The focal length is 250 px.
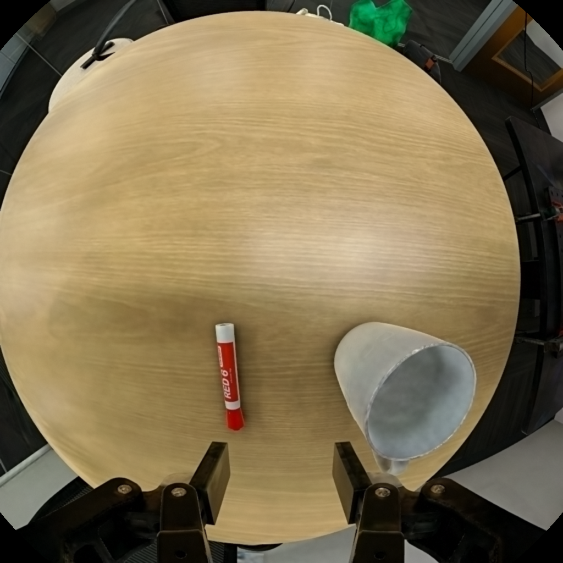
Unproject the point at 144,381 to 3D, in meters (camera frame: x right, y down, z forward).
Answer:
(-0.163, 0.118, 0.251)

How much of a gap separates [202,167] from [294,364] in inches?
9.32

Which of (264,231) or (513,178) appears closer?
(264,231)

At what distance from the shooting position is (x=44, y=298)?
24.9cm

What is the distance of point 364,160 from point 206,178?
178 millimetres

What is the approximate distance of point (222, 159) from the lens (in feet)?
0.822

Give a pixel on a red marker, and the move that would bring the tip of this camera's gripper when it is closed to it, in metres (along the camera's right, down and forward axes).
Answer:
[226,331], offset (-0.053, -0.038, 0.132)

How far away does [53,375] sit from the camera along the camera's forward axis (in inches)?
9.84

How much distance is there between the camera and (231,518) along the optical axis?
0.829 feet

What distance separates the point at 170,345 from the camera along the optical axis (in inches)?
9.89

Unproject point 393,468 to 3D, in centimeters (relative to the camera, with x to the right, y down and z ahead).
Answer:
(8.7, 14.5, 14.3)

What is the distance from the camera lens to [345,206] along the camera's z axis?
252 mm

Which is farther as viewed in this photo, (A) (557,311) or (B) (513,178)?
(B) (513,178)

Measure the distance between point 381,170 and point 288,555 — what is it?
1279 millimetres

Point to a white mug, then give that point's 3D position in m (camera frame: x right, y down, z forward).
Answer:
[405,394], at (0.121, 0.110, 0.207)

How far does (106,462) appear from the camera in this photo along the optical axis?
251mm

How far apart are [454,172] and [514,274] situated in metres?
0.174

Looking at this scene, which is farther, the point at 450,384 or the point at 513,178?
the point at 513,178

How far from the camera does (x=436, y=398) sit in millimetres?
168
